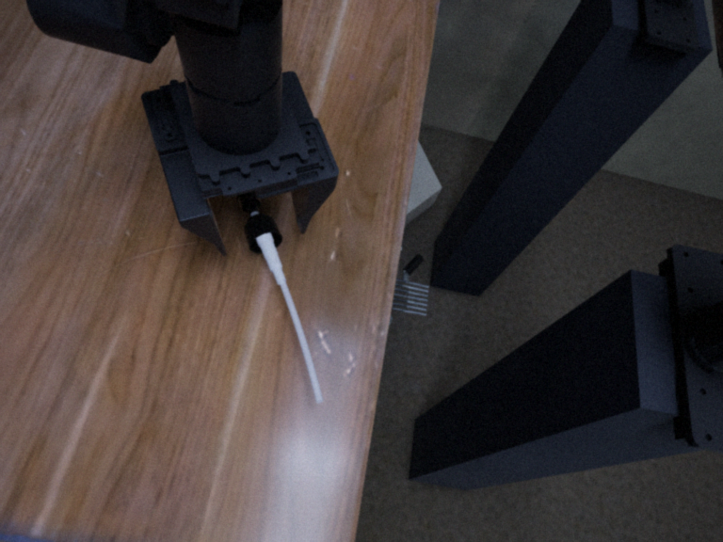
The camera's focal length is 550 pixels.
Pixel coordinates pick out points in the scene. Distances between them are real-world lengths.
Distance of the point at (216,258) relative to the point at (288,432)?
About 16.3 cm
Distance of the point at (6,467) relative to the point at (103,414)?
About 6.9 cm
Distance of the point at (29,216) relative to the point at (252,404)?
About 25.2 cm
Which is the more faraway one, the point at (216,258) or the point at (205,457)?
The point at (216,258)
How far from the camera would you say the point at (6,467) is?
About 38.7 cm
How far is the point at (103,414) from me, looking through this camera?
About 41.2 cm
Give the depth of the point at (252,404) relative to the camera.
About 43.3 cm
